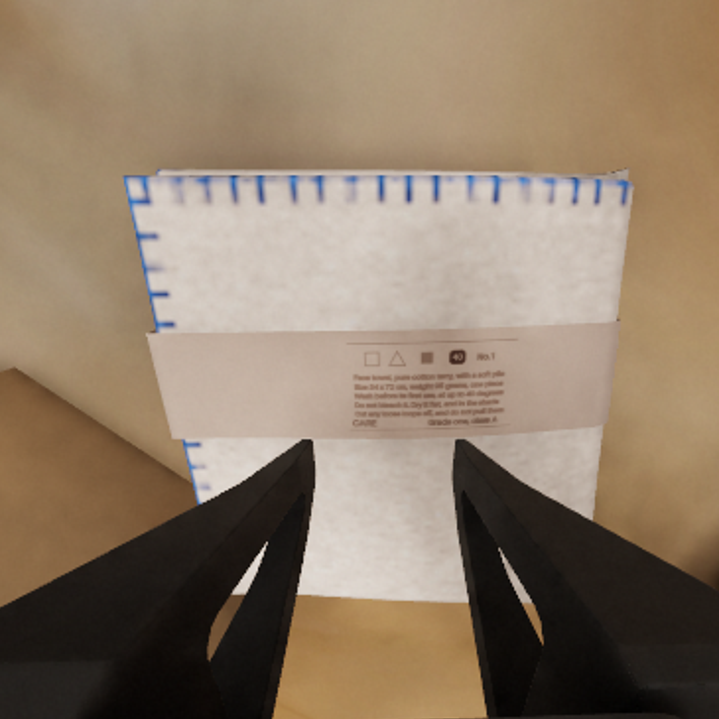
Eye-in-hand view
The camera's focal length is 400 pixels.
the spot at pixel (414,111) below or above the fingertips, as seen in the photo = above
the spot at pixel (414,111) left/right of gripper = right
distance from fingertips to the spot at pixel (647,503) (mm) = 239
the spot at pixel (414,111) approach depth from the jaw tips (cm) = 14
